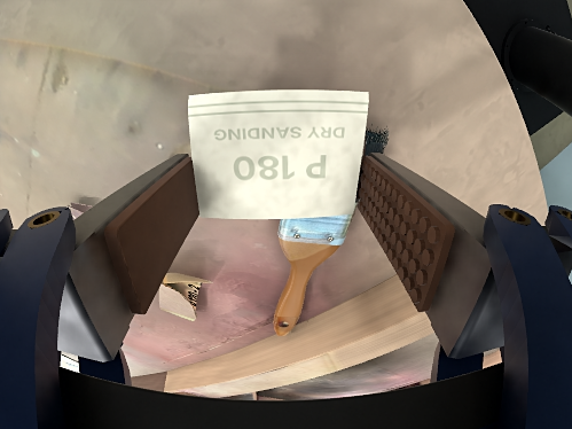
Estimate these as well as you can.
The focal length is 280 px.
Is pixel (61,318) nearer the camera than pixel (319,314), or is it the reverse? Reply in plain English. Between pixel (61,318) and pixel (319,314), the lens is nearest to pixel (61,318).
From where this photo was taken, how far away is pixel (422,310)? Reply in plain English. Pixel (422,310) has a depth from the camera of 0.051 metres.
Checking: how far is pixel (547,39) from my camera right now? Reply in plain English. Pixel (547,39) lies at roughly 0.329 metres from the camera.
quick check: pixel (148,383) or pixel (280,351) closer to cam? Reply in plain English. Of pixel (148,383) and pixel (280,351), the camera is closer to pixel (280,351).
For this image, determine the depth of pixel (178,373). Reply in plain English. Looking through the camera, pixel (178,373) is about 0.354 metres away.
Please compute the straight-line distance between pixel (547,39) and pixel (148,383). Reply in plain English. The estimated distance from pixel (148,383) to pixel (547,39) is 1.028 metres.
